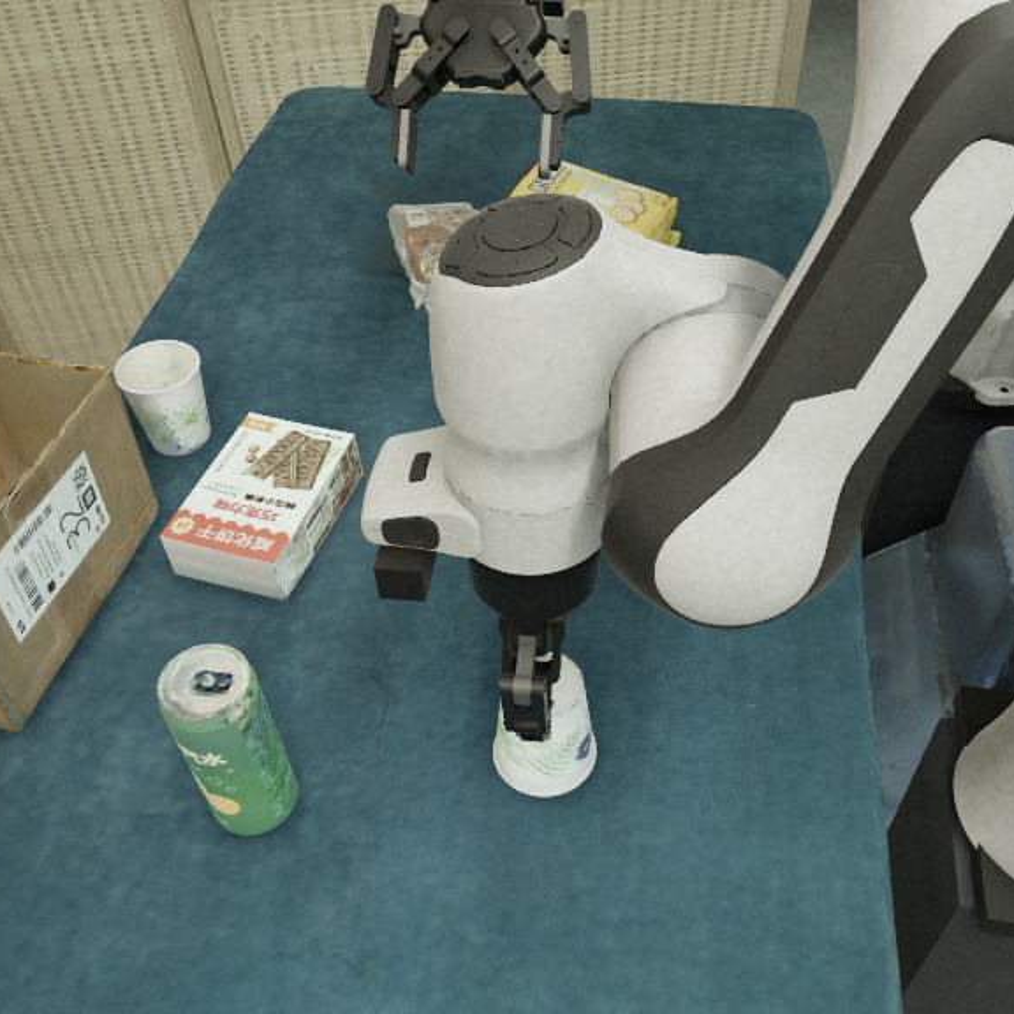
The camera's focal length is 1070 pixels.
Measured point to point, the brown cardboard box located at 23,539 and the green drink can located at 205,727 are 23.3 centimetres apart.
For the green drink can located at 205,727, the width is 5.4 centimetres.
